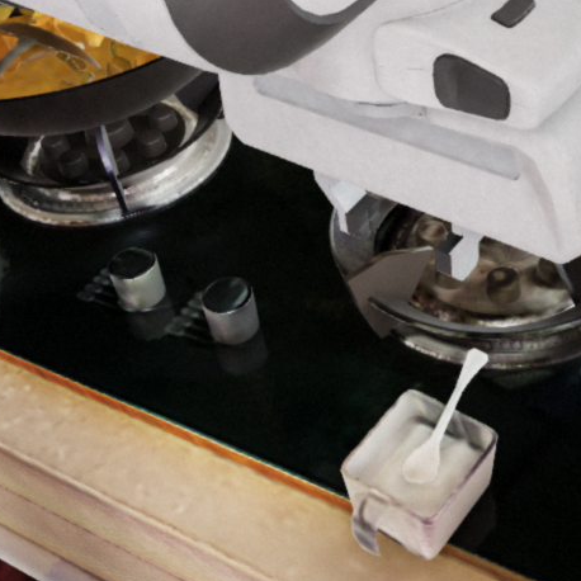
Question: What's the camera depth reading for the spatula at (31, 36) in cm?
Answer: 74.3 centimetres

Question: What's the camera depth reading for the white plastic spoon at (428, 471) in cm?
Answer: 54.3 centimetres

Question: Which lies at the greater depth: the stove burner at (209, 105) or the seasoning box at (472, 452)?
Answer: the stove burner

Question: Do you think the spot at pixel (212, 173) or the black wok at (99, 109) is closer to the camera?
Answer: the black wok at (99, 109)

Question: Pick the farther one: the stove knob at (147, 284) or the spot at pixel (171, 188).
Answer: the spot at pixel (171, 188)

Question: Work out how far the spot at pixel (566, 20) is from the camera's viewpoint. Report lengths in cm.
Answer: 33.8 centimetres

